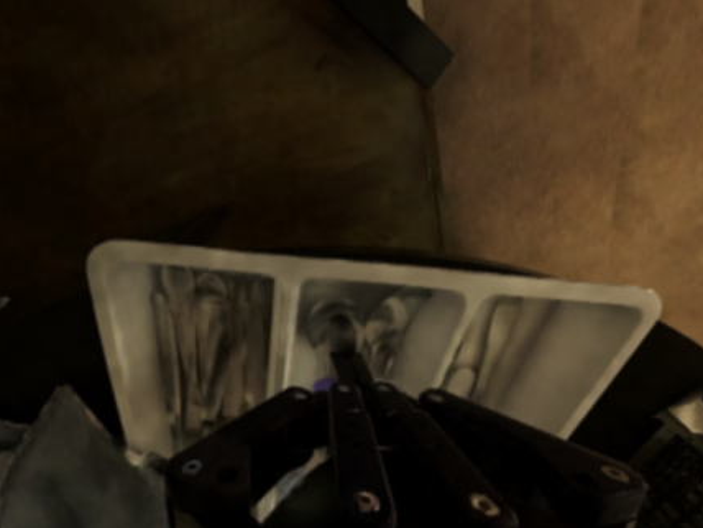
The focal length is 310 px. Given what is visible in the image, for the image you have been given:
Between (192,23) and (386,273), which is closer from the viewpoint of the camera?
(386,273)

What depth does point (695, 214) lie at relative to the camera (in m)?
1.143

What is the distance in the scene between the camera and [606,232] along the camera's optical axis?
1110mm

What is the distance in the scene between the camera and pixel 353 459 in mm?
73

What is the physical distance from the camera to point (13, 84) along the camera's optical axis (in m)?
0.664

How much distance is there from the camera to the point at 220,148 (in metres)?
0.813

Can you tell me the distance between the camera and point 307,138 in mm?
855

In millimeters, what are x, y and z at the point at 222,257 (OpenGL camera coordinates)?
(-64, 1, -137)

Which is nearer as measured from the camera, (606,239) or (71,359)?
(71,359)

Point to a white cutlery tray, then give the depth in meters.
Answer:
[608, 324], 0.207 meters

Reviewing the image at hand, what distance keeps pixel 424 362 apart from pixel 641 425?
23.1 cm

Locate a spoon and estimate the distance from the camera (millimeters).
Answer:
[340, 328], 157 millimeters

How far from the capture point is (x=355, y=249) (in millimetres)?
207

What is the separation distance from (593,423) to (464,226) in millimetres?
764

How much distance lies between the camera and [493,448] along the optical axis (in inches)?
4.07

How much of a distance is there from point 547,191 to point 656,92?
278 millimetres

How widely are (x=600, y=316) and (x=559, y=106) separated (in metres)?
0.905

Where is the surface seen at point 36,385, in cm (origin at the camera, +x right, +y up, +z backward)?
(-25.0, -9.5, -18.1)

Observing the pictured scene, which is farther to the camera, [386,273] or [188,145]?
[188,145]
